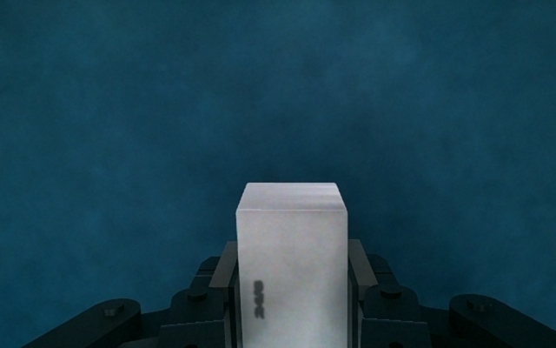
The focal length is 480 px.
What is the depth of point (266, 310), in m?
0.131
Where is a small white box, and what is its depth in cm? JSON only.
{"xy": [291, 294], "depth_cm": 13.0}
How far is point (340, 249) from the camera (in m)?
0.127
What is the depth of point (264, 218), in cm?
12.6
